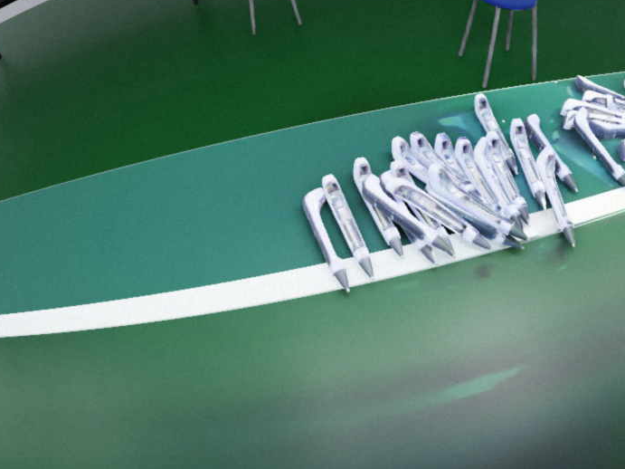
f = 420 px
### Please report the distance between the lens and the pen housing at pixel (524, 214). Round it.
58 centimeters

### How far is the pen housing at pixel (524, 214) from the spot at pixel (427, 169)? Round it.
17 centimeters

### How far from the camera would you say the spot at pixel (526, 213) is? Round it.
58 centimeters

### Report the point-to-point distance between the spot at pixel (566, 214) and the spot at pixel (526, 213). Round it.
7 centimeters

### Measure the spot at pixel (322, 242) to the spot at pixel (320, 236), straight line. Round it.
1 centimeter

